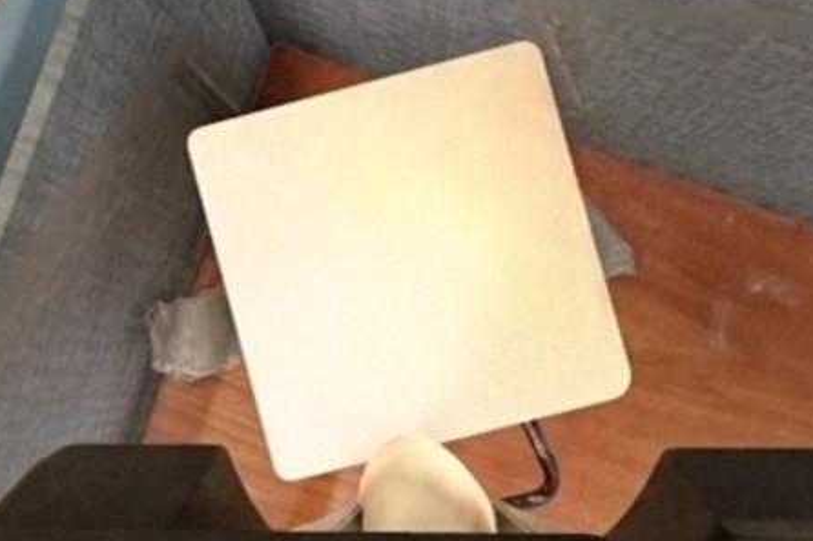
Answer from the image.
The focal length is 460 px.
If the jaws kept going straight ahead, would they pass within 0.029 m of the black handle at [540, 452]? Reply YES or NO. NO
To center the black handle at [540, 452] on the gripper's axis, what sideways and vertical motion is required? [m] 0.059 m to the right, 0.042 m down
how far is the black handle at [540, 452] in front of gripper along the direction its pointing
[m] 0.069 m
